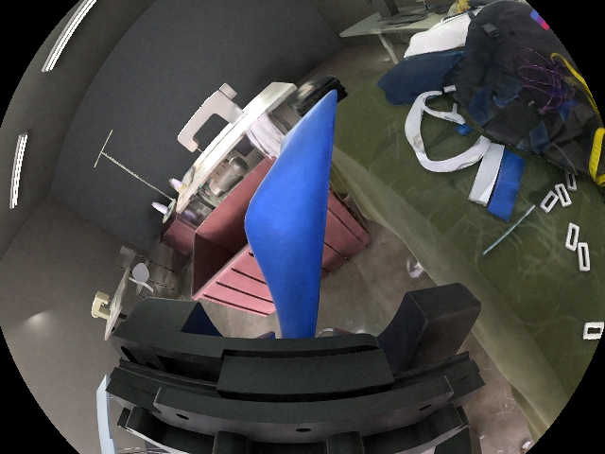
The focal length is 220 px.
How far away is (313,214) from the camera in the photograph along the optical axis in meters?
0.10

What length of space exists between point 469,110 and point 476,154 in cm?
8.3

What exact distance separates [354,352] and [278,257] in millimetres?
80

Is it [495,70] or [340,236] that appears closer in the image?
[495,70]

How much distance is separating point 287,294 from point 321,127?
89 millimetres

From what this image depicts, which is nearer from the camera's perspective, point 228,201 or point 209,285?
point 209,285

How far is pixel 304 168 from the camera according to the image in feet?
0.35

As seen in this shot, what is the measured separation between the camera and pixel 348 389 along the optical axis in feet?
0.09

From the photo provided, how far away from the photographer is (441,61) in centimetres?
35.8

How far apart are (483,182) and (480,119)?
0.11 m

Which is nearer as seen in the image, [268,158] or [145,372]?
[145,372]

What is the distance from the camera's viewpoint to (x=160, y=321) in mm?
39

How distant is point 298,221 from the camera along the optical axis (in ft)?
0.34

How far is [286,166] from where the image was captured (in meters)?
0.12

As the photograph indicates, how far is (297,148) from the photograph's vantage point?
0.388 ft

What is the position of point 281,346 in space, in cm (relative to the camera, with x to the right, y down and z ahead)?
(-0.4, 2.1, 3.5)

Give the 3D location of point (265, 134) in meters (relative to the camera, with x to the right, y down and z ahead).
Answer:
(-0.191, -0.472, 1.046)

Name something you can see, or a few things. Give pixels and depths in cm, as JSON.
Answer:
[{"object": "white strip", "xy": [488, 169], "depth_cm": 23.3}, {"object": "blue fabric strip", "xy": [503, 188], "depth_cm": 21.1}, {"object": "folded blue fabric", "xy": [291, 254], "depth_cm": 10.6}]
